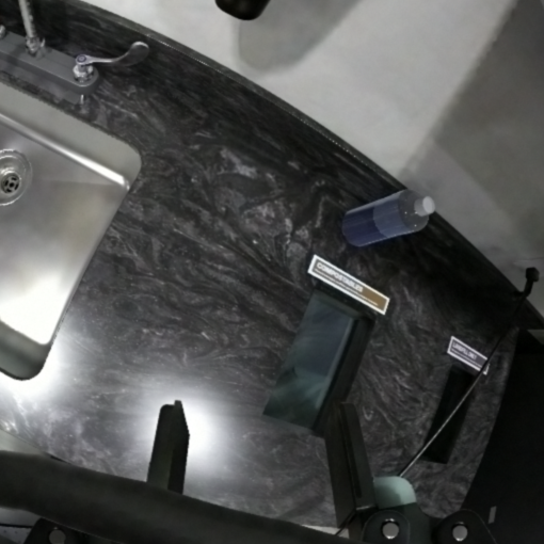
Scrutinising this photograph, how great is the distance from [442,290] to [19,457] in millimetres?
788

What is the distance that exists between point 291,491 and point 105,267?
0.48 m

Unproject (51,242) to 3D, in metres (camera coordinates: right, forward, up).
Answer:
(-0.396, 0.540, 0.051)

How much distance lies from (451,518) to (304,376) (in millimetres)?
730

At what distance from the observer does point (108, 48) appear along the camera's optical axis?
43.6cm

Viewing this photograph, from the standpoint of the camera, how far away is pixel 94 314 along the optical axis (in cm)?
43.7

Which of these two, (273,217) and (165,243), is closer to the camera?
(165,243)

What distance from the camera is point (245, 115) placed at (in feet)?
1.68

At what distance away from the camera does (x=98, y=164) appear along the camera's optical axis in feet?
1.89

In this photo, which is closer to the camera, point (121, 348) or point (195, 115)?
point (121, 348)

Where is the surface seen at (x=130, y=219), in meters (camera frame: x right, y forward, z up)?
(-0.202, 0.467, 0.075)

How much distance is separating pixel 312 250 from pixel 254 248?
10.2 centimetres

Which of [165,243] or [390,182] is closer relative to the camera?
[165,243]

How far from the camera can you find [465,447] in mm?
722

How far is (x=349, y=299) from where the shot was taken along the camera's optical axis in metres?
0.60

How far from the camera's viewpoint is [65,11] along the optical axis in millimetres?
362

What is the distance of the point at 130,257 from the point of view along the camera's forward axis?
464 millimetres
